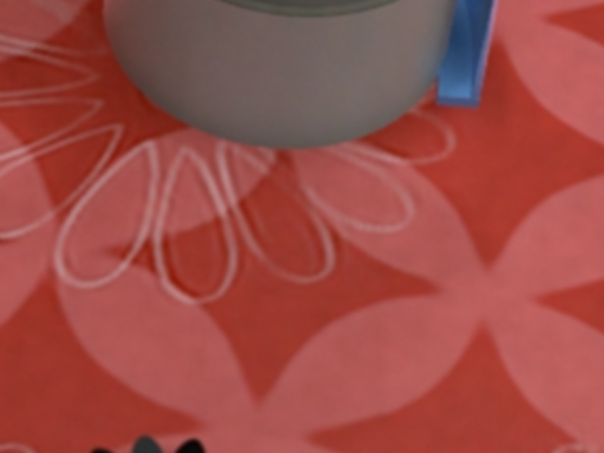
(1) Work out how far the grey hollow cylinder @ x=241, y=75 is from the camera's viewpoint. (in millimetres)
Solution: about 571 mm
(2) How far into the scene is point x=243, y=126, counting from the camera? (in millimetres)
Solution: about 585 mm
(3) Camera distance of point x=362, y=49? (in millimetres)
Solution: about 568 mm
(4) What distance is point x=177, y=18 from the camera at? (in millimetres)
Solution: about 567 mm
